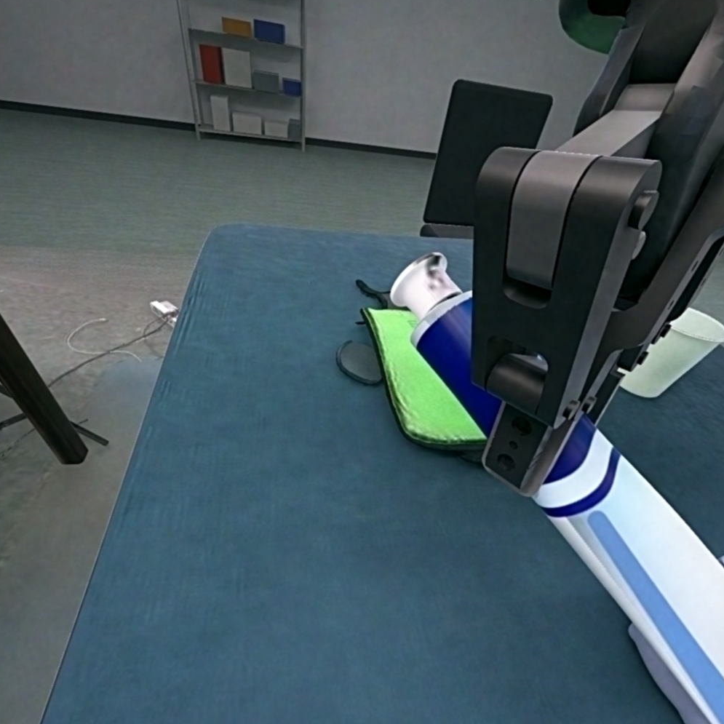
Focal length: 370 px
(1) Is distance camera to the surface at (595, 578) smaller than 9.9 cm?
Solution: No.
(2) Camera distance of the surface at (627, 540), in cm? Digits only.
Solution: 11.1
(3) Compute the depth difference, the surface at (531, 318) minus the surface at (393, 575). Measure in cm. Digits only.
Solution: -14.4
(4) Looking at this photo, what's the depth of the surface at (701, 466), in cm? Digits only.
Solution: 32.5
